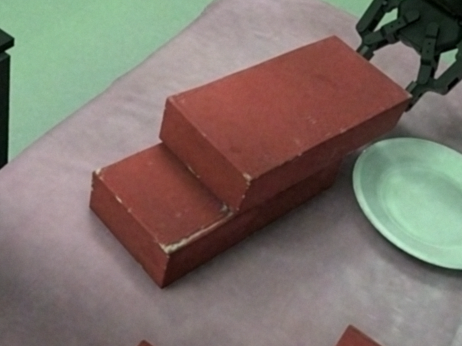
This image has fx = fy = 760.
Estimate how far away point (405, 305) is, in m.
0.725
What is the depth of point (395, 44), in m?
1.058
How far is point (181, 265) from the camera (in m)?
0.684
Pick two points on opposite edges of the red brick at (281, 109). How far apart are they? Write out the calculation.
Actual size ≈ 12.5 cm
Edges: (256, 64), (316, 171)
Size in pixels = √((316 - 256)² + (171 - 64)²) = 123 px
